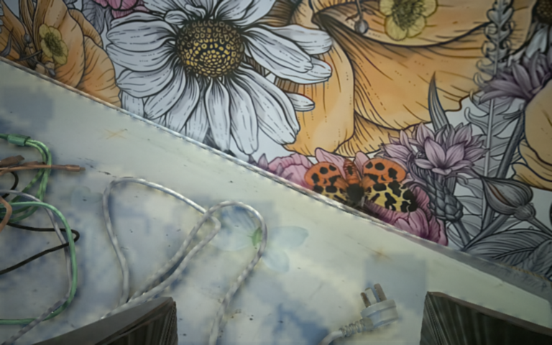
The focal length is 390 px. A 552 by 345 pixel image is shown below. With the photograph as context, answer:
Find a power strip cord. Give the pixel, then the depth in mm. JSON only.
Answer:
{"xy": [135, 300], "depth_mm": 303}

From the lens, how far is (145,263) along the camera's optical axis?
35.8cm

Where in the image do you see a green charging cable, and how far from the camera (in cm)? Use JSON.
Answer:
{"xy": [74, 287], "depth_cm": 30.8}

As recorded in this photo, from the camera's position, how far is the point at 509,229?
48.0 cm

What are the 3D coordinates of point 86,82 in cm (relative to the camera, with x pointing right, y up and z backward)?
(-30.8, 14.7, -63.0)

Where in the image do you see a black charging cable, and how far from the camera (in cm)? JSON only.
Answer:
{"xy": [20, 264], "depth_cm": 30.4}

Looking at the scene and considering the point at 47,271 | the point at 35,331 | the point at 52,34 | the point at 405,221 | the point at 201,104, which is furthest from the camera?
the point at 52,34

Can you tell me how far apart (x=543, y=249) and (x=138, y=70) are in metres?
0.599

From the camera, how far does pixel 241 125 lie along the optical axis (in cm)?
55.6

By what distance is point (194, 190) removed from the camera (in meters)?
0.465

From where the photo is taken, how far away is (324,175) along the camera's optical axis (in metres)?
0.542

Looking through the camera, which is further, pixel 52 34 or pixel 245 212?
pixel 52 34

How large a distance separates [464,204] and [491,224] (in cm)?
4.1

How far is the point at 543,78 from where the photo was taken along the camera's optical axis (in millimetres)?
398

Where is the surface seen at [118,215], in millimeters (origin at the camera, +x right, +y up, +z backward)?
(-162, -44, -401)

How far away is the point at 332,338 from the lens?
13.12 inches

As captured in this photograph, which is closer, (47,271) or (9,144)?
(47,271)

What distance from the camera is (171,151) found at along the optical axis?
52.3cm

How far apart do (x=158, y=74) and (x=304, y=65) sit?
22.7cm

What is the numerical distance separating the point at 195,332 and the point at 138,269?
3.20 inches

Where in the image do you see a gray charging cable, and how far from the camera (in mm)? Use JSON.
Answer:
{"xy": [67, 267], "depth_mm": 328}
